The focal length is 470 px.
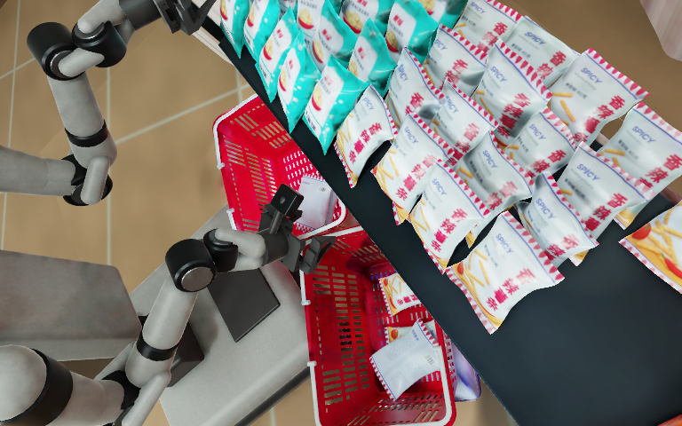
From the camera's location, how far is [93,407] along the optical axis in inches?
26.40

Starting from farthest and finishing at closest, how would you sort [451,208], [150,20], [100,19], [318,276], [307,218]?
[307,218] > [318,276] > [150,20] > [100,19] > [451,208]

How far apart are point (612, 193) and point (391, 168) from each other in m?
0.29

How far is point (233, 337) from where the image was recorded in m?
1.12

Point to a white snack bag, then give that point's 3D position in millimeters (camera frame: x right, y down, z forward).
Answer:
(390, 358), at (101, 300, 964)

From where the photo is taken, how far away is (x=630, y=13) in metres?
1.10

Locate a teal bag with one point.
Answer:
(296, 69)

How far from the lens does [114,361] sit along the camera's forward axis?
0.79 metres

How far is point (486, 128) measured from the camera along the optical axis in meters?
0.64

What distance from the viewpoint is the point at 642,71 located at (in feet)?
3.49

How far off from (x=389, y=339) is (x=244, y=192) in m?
0.47

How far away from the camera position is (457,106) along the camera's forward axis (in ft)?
2.15

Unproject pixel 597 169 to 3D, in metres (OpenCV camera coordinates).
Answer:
(0.307, -0.053, 0.562)

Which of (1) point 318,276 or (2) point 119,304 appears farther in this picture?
(1) point 318,276

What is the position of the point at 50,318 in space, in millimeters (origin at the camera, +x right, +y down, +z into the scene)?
(-448, 162, 723)

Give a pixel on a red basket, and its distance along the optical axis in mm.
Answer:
(335, 414), 892 mm

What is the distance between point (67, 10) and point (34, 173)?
5.644ft

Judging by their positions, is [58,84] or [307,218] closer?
[58,84]

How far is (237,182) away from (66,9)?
166.2cm

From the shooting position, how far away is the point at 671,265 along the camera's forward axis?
1.831 ft
